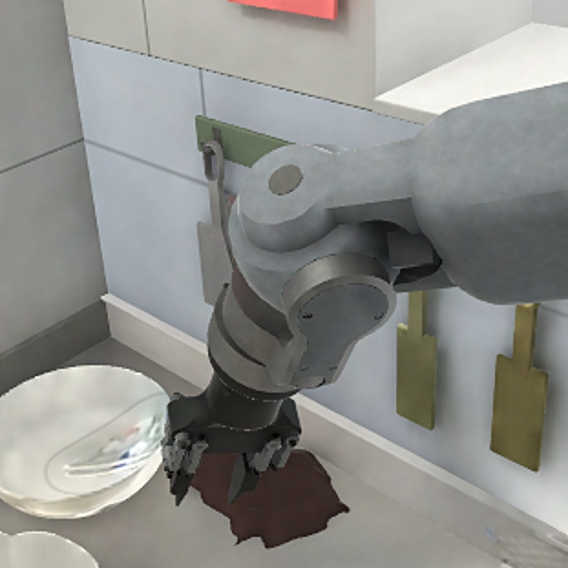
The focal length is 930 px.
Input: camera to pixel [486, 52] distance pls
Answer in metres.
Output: 0.767 m
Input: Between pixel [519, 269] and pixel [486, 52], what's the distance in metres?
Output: 0.364 m
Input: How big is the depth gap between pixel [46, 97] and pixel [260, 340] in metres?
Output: 0.395 m
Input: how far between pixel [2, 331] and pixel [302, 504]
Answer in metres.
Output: 0.375 m
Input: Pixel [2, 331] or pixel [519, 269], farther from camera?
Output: Pixel [2, 331]
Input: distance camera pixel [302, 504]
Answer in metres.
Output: 0.848 m
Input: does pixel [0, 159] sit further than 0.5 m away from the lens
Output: Yes
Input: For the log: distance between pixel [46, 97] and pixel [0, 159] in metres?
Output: 0.080 m
